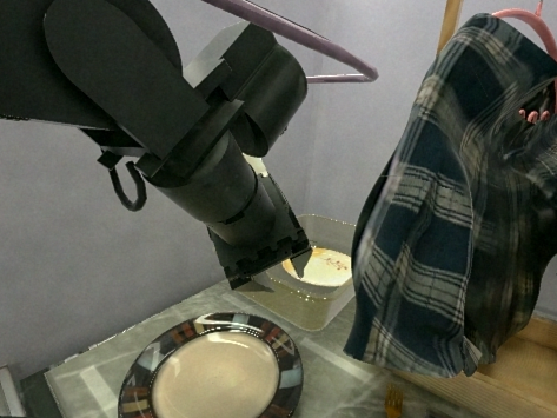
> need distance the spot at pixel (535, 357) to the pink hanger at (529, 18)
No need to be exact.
about 20 inches
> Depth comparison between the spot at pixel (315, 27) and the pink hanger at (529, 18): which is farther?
the spot at pixel (315, 27)
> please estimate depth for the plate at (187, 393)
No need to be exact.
about 13 inches
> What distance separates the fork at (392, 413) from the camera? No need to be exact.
about 12 inches
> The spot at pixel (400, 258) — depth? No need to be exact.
about 9 inches
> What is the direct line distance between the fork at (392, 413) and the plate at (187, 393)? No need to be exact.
about 10 inches
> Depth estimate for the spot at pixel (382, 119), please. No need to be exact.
about 28 inches
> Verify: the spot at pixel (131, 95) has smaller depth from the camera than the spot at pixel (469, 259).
yes
